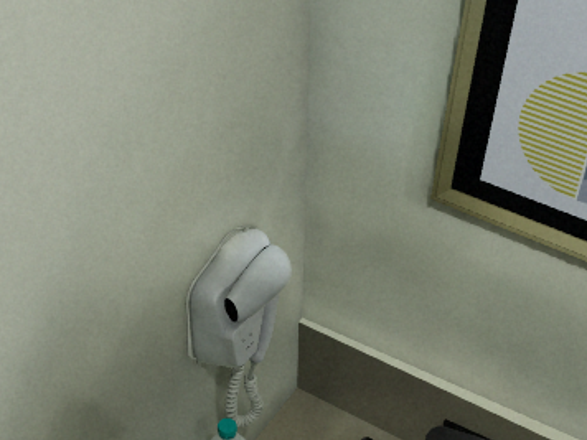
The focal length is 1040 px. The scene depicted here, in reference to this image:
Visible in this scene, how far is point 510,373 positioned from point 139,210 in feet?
2.503

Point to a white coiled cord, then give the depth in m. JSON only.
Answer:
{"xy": [230, 399], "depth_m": 1.728}

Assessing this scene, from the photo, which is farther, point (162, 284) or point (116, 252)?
point (162, 284)

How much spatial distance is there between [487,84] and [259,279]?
1.453 ft

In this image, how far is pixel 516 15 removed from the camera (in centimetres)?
140.3

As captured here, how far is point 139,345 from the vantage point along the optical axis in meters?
1.483

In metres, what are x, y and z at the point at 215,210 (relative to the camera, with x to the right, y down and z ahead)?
(-0.116, -0.015, 1.543)

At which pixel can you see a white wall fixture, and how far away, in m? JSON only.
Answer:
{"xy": [221, 333], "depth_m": 1.574}

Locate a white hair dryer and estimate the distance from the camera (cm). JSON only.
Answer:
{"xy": [249, 285], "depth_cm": 157.3}

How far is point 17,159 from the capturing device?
3.632ft

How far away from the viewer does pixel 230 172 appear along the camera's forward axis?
154.3 centimetres

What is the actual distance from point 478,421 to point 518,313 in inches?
10.18

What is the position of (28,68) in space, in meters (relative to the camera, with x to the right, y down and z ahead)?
(-0.277, -0.159, 1.073)

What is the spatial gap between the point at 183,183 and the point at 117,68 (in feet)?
0.871

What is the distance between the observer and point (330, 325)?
197.0 cm

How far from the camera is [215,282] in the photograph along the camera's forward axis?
1.560 meters

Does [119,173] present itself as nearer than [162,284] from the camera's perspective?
Yes

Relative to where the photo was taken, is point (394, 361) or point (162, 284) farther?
point (394, 361)

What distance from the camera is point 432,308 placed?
5.914 ft

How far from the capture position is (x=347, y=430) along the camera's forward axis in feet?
6.651
